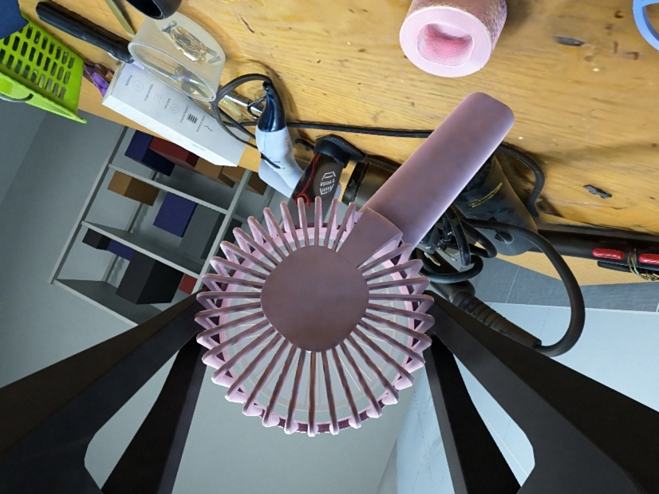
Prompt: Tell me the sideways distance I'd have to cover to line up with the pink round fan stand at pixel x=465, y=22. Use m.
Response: The arm's lateral step to align the jaws with the pink round fan stand at pixel x=465, y=22 is 0.060 meters to the right.

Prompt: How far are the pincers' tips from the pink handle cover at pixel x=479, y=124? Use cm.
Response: From the fingertips, the distance to the pink handle cover at pixel x=479, y=124 comes to 9.2 centimeters.

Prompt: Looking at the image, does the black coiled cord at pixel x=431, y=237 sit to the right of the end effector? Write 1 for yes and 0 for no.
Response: 1

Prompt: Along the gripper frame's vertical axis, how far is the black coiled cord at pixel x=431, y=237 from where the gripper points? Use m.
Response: The gripper's vertical error to the black coiled cord at pixel x=431, y=237, expressed in its own frame, is 0.042 meters down.

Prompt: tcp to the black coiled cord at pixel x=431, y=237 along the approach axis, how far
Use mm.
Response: For the fingertips to be even with the black coiled cord at pixel x=431, y=237, the arm must advance 119 millimeters.

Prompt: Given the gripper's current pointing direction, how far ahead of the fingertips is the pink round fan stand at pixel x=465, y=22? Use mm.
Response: Ignoring sideways offset, the pink round fan stand at pixel x=465, y=22 is ahead of the fingertips along the tool axis by 71 millimeters.

